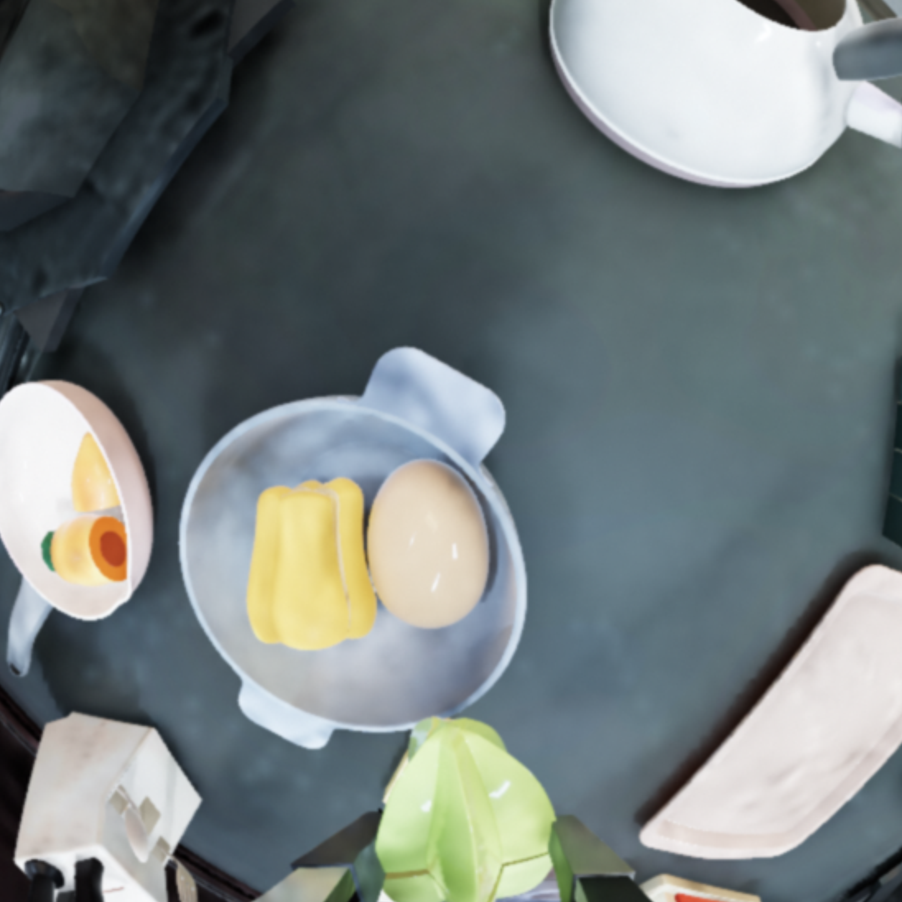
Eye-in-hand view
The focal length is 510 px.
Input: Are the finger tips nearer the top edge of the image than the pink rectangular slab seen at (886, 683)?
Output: No.
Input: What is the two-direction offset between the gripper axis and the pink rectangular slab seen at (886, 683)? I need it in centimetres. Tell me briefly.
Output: Move 23.7cm to the right and 4.7cm down.
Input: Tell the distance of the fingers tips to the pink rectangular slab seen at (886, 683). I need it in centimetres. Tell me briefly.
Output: About 26.7cm from the pink rectangular slab seen at (886, 683).
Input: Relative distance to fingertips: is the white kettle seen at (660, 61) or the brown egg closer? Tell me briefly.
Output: closer: the brown egg
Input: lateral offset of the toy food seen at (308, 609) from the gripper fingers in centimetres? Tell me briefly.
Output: Looks like 5.4cm to the left.
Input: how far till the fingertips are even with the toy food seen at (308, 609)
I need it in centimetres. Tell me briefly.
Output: 4.6cm forward.
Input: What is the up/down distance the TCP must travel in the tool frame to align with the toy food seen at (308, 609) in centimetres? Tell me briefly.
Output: Shift 4.4cm up to line up.
